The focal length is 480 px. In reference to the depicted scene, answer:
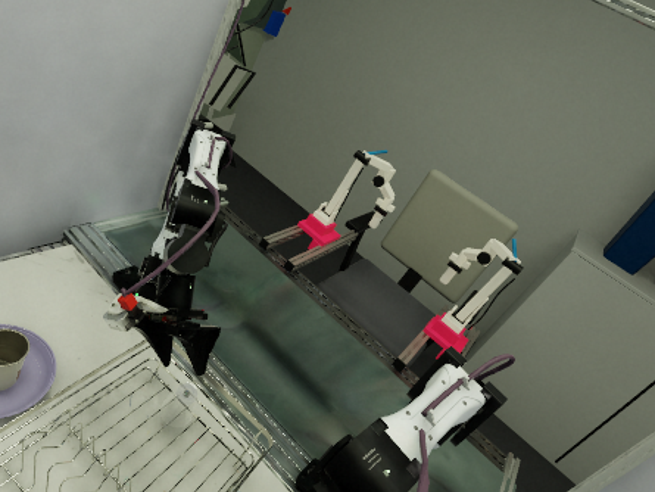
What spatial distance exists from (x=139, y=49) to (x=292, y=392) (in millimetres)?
845

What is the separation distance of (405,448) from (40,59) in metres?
0.889

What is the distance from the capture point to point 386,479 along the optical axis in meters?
0.476

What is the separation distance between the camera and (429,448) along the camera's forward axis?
1.742ft

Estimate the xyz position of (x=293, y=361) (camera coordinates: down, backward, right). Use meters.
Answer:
(0.281, -1.187, -0.091)

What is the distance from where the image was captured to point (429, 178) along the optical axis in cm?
210.4

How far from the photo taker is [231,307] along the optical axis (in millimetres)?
1225

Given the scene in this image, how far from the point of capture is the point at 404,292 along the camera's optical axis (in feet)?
7.299

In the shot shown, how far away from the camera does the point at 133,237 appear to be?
4.067 feet

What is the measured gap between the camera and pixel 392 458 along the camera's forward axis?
496mm

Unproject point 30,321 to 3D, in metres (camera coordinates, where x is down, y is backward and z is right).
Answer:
(0.151, -0.905, -0.599)

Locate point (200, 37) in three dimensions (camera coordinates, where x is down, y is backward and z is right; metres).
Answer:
(-0.511, -1.107, -0.313)

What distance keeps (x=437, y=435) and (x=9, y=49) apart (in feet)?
2.964

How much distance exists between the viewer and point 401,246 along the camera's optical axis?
2.240 metres

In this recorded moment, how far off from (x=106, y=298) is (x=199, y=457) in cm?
41.4

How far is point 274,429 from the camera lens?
1009 mm

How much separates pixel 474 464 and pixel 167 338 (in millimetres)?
846
